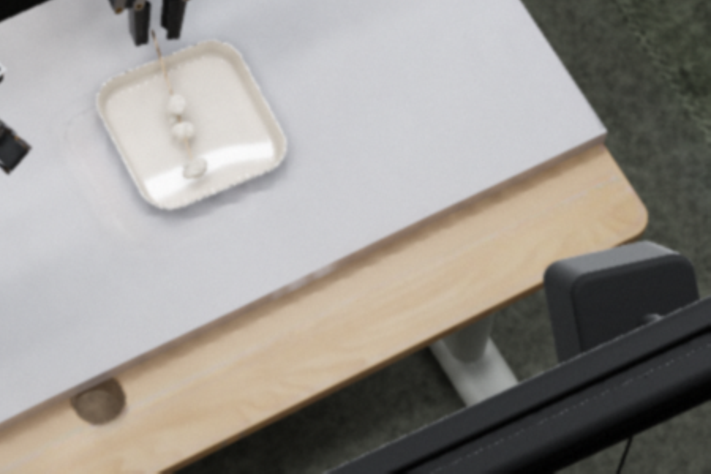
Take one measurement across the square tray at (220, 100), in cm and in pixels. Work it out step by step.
Real size ≈ 14.8 cm
Edges: (120, 153), (262, 94)
Size in the image = √((262 − 120)² + (153 − 94)²) = 154 px
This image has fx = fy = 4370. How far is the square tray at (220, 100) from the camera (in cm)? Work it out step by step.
Distance from the camera = focal length × real size / size in the image = 4370 × 14.8 / 154 = 420.0 cm
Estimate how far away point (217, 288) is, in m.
4.082
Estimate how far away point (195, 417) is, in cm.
404.3
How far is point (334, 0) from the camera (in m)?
4.233
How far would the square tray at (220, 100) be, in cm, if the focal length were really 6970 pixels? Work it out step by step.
Distance from the camera = focal length × real size / size in the image = 6970 × 14.8 / 154 = 669.8 cm
